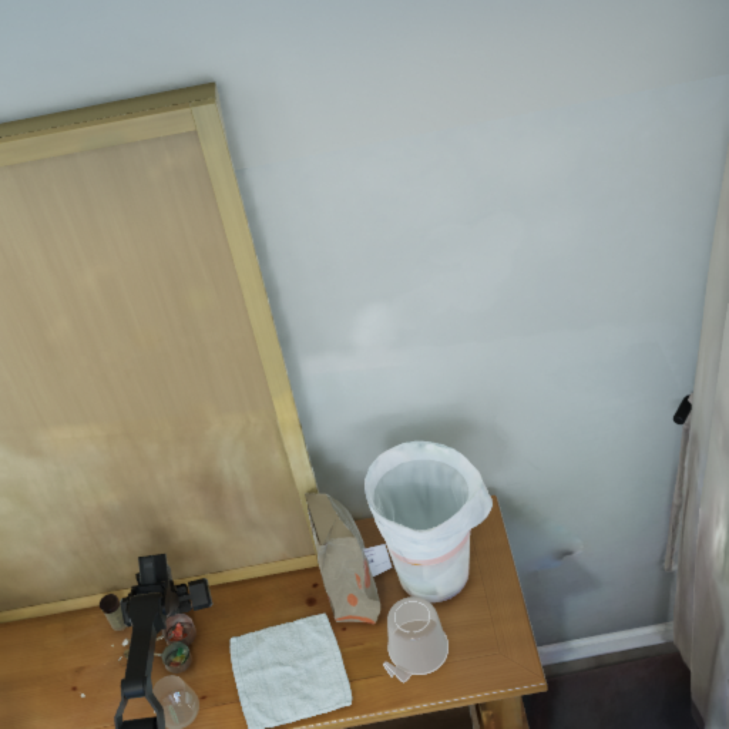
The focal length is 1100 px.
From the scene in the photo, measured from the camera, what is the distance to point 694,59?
6.193ft

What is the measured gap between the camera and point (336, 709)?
2.266 metres

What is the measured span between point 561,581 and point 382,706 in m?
0.862

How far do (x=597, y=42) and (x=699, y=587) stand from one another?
4.741 ft

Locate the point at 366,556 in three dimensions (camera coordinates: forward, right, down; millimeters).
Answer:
(2377, 5, 415)

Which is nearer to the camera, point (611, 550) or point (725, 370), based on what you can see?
point (725, 370)

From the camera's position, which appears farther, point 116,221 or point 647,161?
point 647,161

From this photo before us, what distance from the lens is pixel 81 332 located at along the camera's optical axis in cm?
201.5

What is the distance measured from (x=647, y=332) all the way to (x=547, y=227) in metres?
0.394

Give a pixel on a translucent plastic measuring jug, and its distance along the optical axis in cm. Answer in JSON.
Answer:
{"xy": [410, 655], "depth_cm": 225.6}

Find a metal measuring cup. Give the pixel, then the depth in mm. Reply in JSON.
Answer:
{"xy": [188, 638], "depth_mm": 2410}

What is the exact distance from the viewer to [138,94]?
1799mm

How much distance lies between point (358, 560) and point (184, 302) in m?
0.664

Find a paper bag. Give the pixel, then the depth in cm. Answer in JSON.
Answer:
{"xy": [355, 570], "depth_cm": 229.9}

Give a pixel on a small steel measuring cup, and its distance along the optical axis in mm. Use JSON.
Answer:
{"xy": [184, 667], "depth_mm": 2369}

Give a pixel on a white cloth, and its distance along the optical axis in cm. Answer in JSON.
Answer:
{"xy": [294, 671], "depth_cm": 233.3}

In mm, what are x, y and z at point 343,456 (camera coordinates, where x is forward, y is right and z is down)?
(2485, -47, 208)

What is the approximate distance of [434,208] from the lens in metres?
2.037

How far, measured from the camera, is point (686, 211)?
212.0 centimetres

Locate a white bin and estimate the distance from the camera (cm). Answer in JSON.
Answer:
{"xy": [426, 493], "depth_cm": 239.7}

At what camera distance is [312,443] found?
8.010ft

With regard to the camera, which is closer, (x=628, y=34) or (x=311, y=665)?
(x=628, y=34)

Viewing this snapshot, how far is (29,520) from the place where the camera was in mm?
2323
